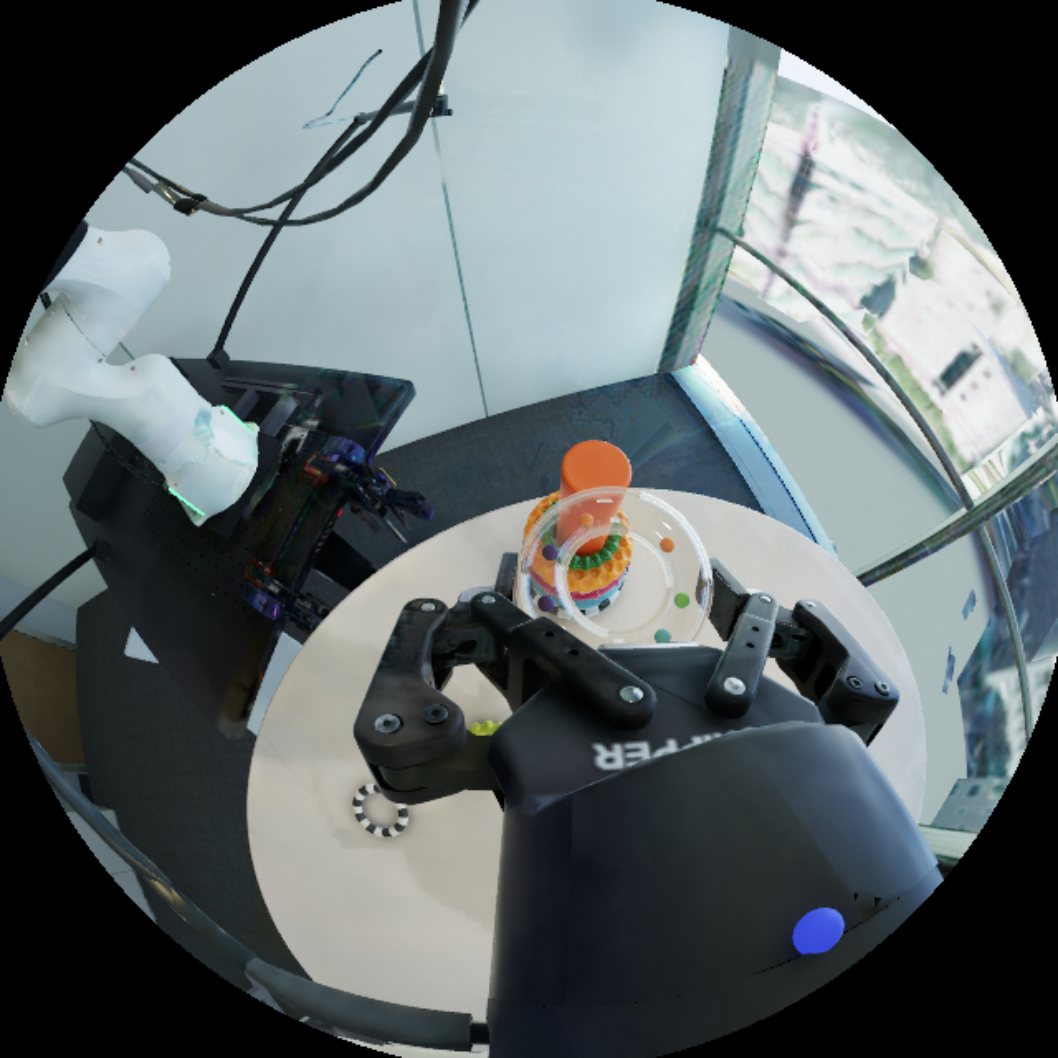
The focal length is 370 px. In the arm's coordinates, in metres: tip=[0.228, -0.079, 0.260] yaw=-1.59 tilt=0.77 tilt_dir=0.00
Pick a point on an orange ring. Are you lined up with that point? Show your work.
Orange ring: at (594, 577)
Spot straight below the gripper: (573, 627)
Offset right in the picture ≈ 0.008 m
Offset up in the picture ≈ 0.022 m
Picture right, in the arm's axes = (cos(yaw), sin(yaw)) = (cos(-1.59), sin(-1.59)) = (-0.019, -1.000)
Picture up, in the arm's axes = (-sin(yaw), cos(yaw)) = (1.000, -0.019)
Move = offset right * picture right + offset up * picture up = 0.008 * (-0.019, -1.000) + 0.022 * (1.000, -0.019) = (0.022, -0.008) m
Goal = tip + move = (0.228, -0.079) + (0.022, -0.008) = (0.250, -0.087) m
Distance to move = sqrt(0.022^2 + (-0.008)^2) = 0.023 m
Lined up (within 0.02 m)? 0.023 >= 0.02, so no
